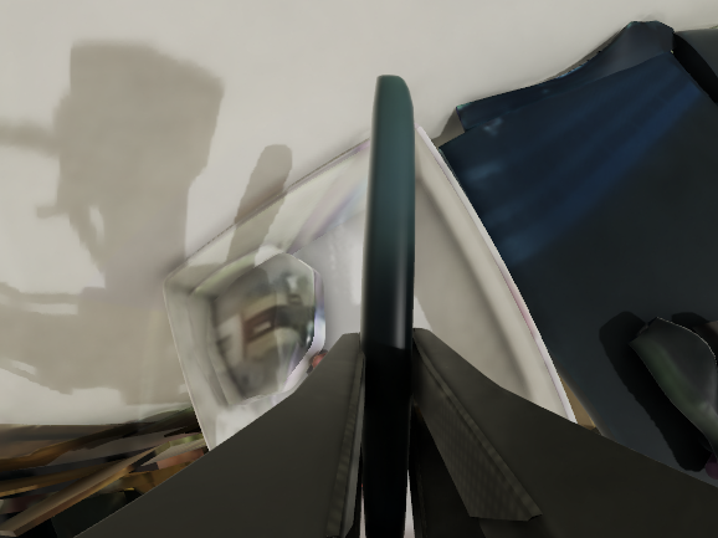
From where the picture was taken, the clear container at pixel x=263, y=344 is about 17.4 cm away.
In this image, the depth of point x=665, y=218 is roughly 12.8 cm.
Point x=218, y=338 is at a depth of 19.1 cm.
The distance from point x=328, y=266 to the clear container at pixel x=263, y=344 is 5.7 cm.
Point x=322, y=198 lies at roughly 17.4 cm from the camera.
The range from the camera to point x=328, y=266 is 19.6 cm.
